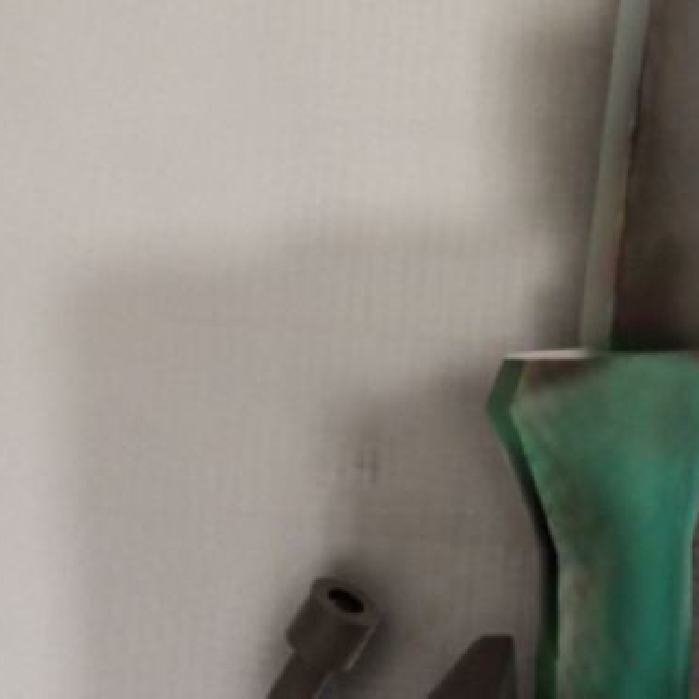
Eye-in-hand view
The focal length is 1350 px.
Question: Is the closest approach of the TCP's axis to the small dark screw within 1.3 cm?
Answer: Nope.

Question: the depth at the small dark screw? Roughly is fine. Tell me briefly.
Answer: The depth is 13 cm.

